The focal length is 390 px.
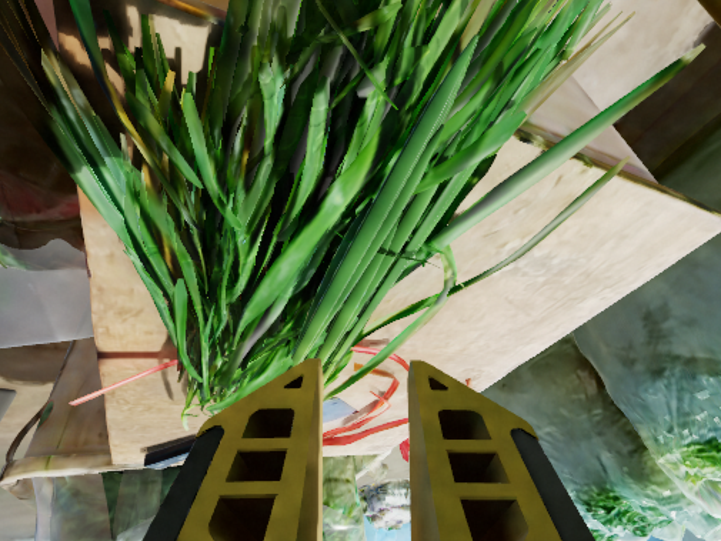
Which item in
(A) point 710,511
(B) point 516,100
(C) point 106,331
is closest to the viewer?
(B) point 516,100

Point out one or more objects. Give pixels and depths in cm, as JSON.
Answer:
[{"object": "green vegetable stalk", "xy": [420, 154], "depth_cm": 14.0}, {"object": "red tie strip", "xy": [397, 423], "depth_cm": 54.6}]

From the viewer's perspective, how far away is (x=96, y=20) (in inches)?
5.55

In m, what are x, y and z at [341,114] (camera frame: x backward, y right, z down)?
(-0.170, -0.008, -0.068)

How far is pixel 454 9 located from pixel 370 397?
41.3 cm

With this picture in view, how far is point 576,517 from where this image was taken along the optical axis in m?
0.069

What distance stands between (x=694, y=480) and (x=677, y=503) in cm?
8.5

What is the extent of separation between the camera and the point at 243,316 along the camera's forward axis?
0.193 metres

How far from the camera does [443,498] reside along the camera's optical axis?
0.238 ft

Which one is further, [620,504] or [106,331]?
[620,504]

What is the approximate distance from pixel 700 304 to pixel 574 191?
60.6cm

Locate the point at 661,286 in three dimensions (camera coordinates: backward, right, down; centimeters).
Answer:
(-70.6, 54.8, 2.9)

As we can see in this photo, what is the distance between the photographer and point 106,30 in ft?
0.472

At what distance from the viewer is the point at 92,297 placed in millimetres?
259

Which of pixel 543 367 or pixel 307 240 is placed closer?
pixel 307 240

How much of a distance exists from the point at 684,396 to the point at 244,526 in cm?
86.9

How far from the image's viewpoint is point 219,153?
17.6 cm

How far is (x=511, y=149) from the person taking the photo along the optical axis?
211 millimetres
